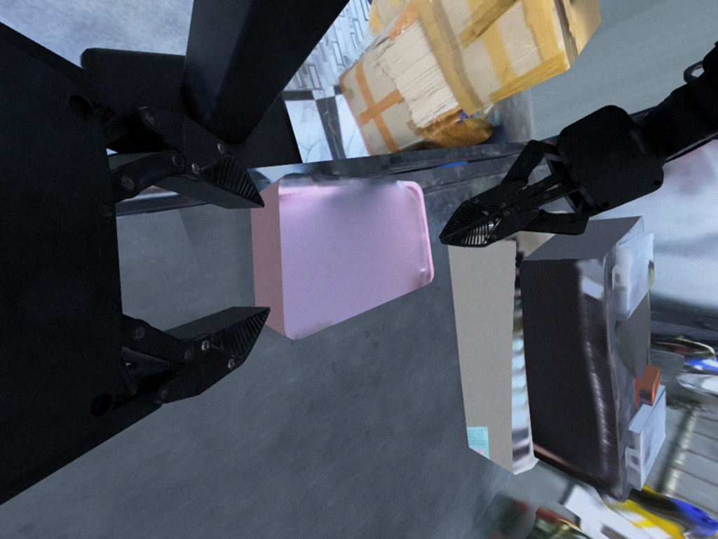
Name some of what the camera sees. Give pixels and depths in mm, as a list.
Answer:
- pink box [263, 215]: 221 mm
- dark grey box [571, 366]: 346 mm
- beige box [479, 281]: 396 mm

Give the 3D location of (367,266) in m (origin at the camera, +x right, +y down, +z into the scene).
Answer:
(0.008, -0.003, 0.242)

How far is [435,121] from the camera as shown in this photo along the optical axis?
1.11 m

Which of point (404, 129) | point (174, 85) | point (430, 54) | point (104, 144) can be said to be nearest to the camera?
point (104, 144)

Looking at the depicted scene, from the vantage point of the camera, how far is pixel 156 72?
82.3 cm

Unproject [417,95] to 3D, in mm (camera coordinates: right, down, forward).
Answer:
(228, -677, 1066)

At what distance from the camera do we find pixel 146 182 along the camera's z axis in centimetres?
9.4

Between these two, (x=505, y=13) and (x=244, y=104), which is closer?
(x=244, y=104)

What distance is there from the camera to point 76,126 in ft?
0.20

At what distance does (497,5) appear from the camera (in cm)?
75.9

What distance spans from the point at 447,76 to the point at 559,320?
100.5cm

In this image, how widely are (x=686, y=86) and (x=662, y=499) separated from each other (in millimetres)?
602

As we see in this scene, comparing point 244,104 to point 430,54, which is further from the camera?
point 430,54

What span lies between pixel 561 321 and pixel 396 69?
3.594 ft

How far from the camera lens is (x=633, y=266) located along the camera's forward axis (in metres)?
0.33

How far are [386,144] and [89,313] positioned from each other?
1392 millimetres

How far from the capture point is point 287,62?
0.56 meters

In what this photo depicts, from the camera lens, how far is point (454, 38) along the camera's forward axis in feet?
2.87
